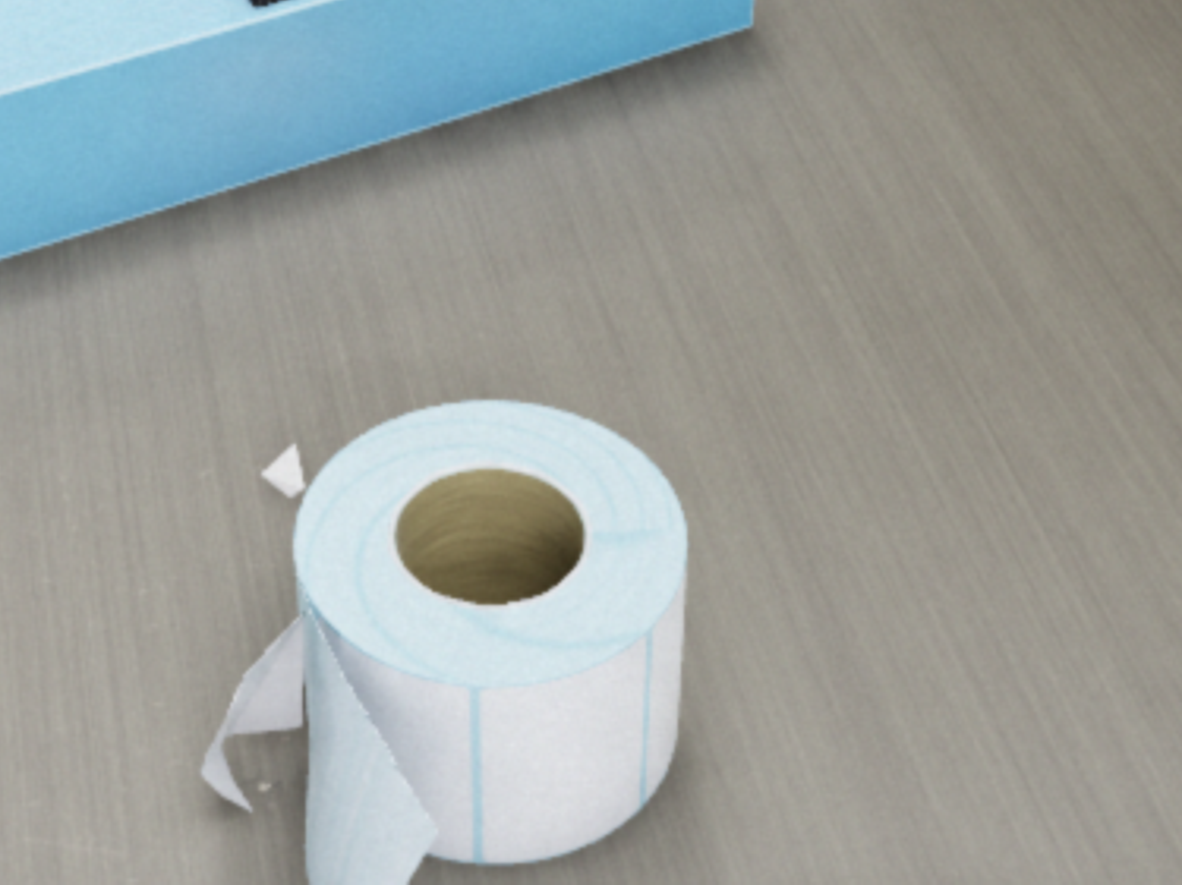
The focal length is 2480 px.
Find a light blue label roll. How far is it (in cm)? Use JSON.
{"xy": [531, 735], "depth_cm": 52.6}
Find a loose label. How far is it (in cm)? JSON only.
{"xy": [282, 694], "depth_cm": 56.6}
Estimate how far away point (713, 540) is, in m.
0.627
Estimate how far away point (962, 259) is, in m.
0.707
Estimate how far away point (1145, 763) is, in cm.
56.5
